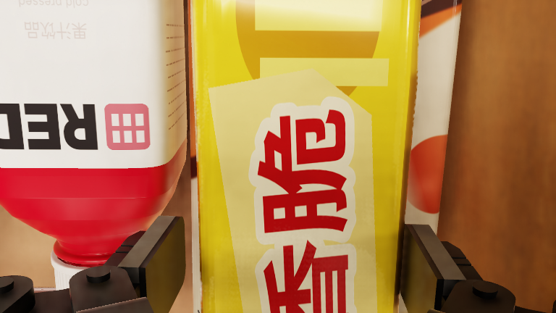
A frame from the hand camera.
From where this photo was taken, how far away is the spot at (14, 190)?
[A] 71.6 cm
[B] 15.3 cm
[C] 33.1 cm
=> [B] 15.3 cm
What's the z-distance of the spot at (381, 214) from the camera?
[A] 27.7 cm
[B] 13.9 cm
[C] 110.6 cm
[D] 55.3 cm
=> [B] 13.9 cm
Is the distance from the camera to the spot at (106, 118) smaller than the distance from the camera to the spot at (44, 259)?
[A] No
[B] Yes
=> [B] Yes
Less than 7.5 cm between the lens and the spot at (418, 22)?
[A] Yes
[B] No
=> [B] No
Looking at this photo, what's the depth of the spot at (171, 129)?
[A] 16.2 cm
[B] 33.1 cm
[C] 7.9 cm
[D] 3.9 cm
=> [A] 16.2 cm
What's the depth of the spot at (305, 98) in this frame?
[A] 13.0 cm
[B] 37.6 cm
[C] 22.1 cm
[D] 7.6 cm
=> [A] 13.0 cm
